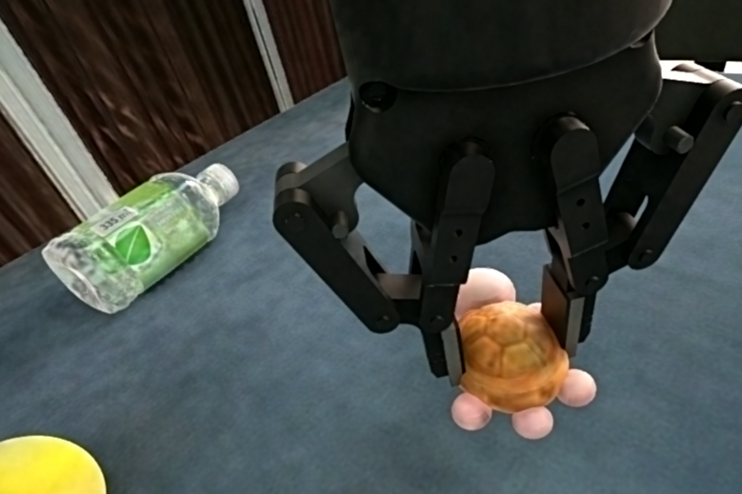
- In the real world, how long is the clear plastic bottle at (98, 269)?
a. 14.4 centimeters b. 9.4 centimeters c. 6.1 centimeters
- a
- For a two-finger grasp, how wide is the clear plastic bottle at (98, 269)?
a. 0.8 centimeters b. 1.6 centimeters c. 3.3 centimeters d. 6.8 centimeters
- d
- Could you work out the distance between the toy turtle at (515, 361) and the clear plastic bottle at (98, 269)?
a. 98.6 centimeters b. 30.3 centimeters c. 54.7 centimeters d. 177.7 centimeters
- b
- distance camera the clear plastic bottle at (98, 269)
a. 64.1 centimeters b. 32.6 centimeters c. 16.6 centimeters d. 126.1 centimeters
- b
